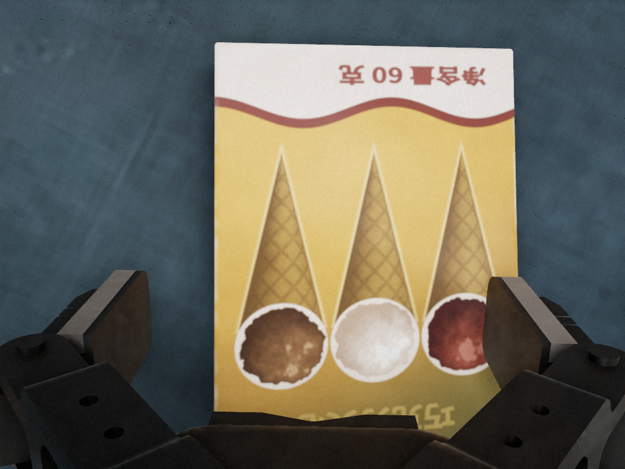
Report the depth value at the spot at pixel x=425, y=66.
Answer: 16.8cm.
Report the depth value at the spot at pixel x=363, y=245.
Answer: 16.5cm.
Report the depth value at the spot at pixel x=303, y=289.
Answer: 16.3cm.
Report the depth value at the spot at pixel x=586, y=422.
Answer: 7.8cm.
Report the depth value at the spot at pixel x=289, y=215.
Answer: 16.3cm.
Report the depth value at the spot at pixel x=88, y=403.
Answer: 8.3cm.
